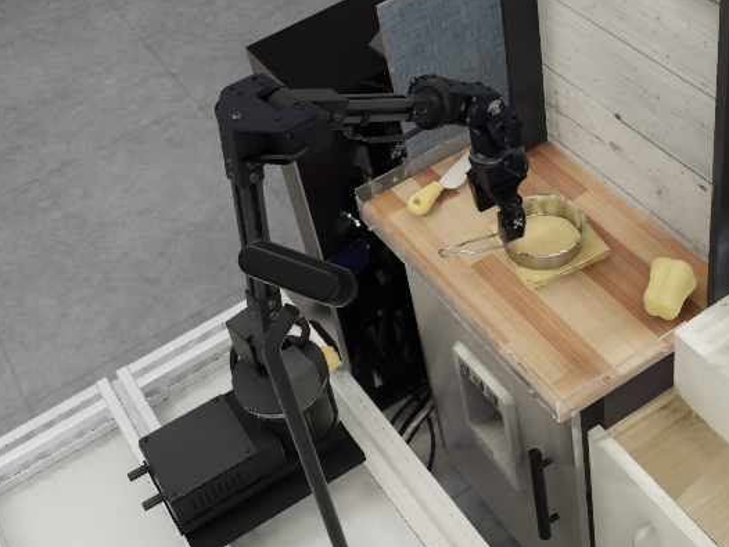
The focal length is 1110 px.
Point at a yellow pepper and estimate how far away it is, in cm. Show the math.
Pixel: (665, 305)
Edge pixels: (663, 318), (678, 259)
Size in the image = √((678 − 663)² + (318 − 259)²) = 61 px
Real size ≈ 6.4 cm
Distance from the camera = focal length × real size / size in the image = 1110 × 6.4 / 61 = 116.5 cm
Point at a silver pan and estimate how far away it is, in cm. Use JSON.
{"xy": [525, 261], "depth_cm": 124.3}
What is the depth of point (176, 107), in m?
2.542
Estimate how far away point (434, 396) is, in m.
1.585
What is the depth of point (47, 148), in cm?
251.5
